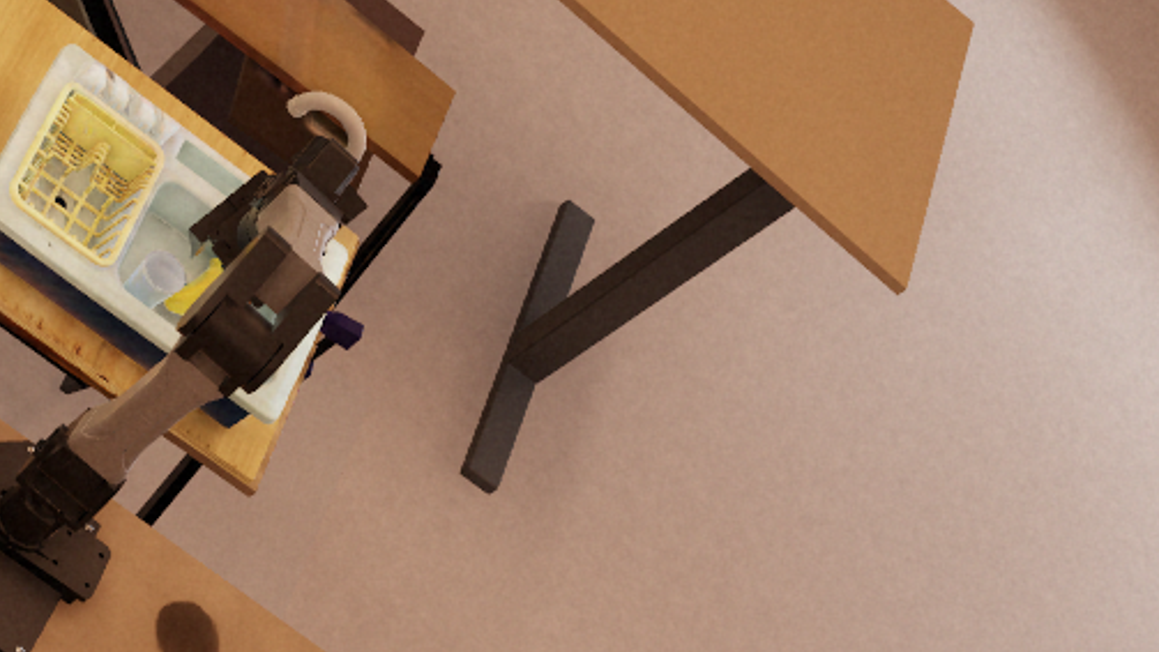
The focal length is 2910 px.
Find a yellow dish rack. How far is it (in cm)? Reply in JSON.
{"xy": [81, 114], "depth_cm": 304.5}
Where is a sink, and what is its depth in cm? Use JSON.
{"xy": [201, 183], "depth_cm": 309.5}
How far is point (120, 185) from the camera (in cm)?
310.5
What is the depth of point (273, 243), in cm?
261.0
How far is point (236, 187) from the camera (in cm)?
313.8
